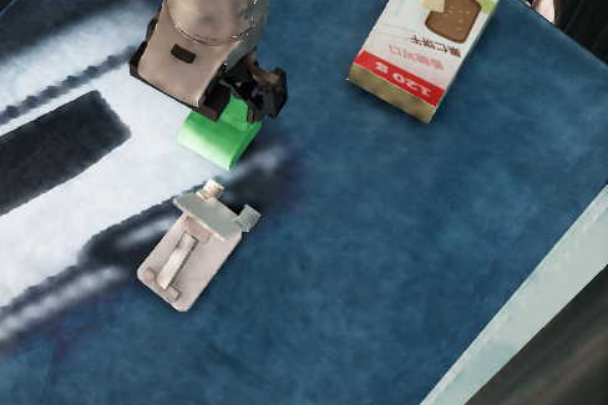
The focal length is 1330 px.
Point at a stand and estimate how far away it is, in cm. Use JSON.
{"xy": [176, 267], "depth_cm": 136.5}
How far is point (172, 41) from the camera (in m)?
1.141
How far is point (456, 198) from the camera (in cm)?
142.7
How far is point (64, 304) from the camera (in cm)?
139.5
